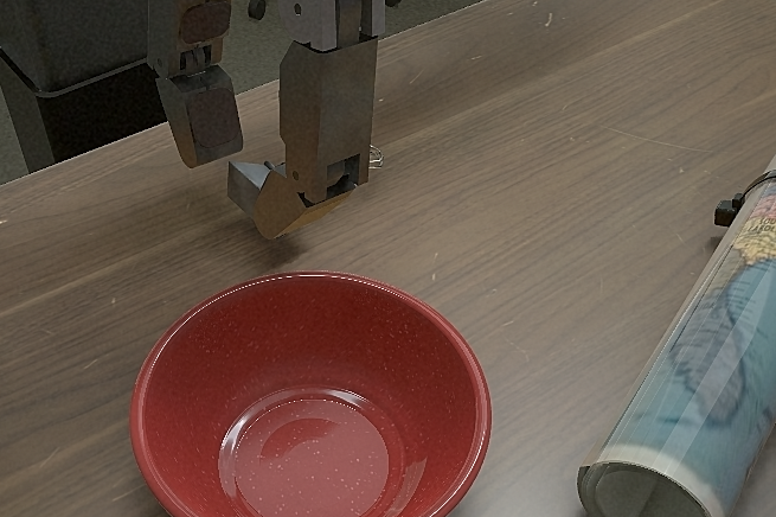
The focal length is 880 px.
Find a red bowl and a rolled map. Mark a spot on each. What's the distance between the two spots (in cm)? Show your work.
Red bowl: pixel (364, 380), depth ~ 45.9 cm
Rolled map: pixel (688, 391), depth ~ 38.5 cm
Difference in the image plane ~ 13.8 cm
Depth difference = 45.9 - 38.5 = 7.4 cm
Straight-line distance = sqrt(difference in the image plane**2 + depth difference**2) = sqrt(13.8**2 + 7.4**2) = 15.7 cm
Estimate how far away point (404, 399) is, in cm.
44.6
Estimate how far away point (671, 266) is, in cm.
52.3
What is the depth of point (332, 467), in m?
0.433
